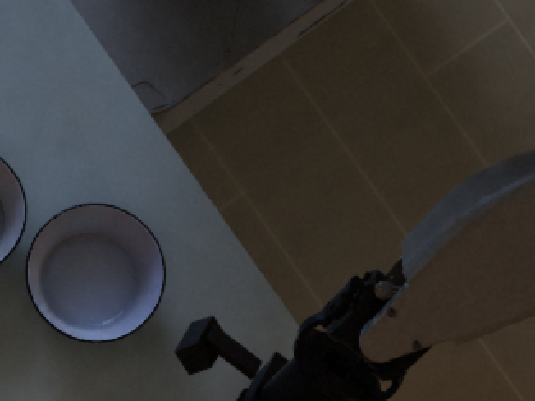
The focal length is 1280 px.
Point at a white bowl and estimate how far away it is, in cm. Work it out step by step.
Position in the image: (74, 253)
Edges: (45, 223), (146, 323)
Apparent size = sqrt((146 - 45)^2 + (323 - 223)^2) = 142 px
Real size ≈ 11.7 cm
Distance = focal length * real size / apparent size = 1280 * 11.7 / 142 = 105.5 cm
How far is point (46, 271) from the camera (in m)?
1.104
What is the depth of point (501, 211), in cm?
86.5
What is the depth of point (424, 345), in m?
0.902
